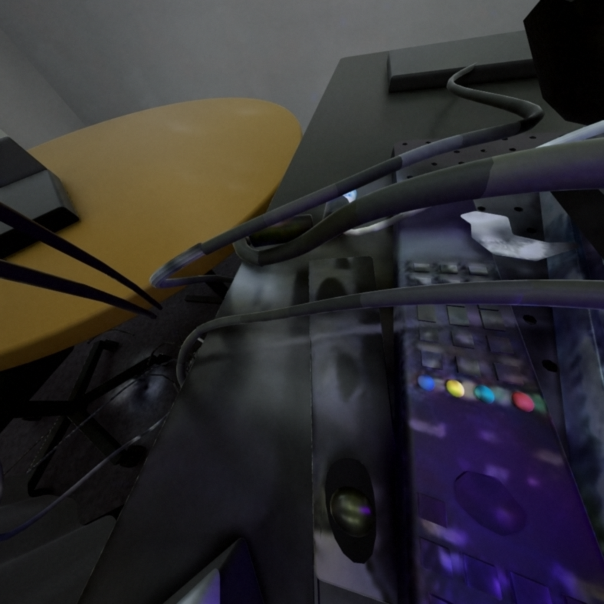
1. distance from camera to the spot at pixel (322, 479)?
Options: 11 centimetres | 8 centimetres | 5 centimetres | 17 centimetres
8 centimetres
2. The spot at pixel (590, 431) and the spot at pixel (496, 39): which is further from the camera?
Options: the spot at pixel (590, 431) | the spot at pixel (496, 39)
the spot at pixel (496, 39)
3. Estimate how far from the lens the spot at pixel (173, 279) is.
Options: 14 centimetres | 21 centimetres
14 centimetres
